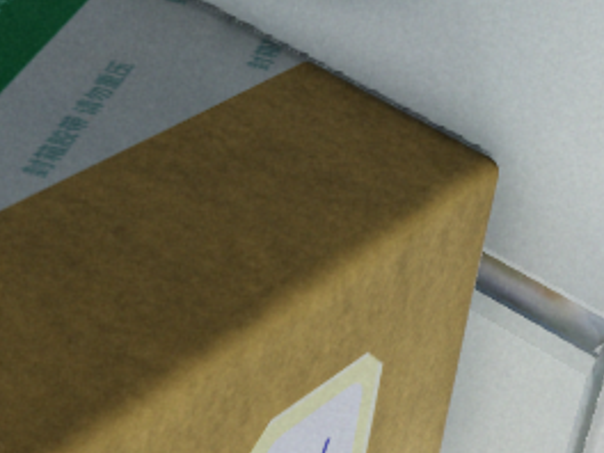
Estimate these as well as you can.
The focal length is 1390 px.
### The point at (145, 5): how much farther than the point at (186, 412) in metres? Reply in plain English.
The additional distance from the camera to the point at (145, 5), beyond the point at (186, 412), is 0.052 m.

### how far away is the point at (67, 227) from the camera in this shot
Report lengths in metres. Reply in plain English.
The point at (67, 227) appears at a camera distance of 0.143 m.

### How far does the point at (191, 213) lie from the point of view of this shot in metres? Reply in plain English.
From the viewpoint of this photo, the point at (191, 213) is 0.147 m away.

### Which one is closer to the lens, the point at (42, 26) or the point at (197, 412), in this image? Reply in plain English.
Comparing how far the point at (42, 26) and the point at (197, 412) are from the camera, the nearer is the point at (197, 412).

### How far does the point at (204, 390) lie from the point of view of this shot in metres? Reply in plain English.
From the viewpoint of this photo, the point at (204, 390) is 0.131 m away.

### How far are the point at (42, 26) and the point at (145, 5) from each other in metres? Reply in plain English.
The distance of the point at (42, 26) from the point at (145, 5) is about 0.014 m.

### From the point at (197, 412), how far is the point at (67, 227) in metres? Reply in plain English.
The 3D distance between the point at (197, 412) and the point at (67, 227) comes to 0.025 m.

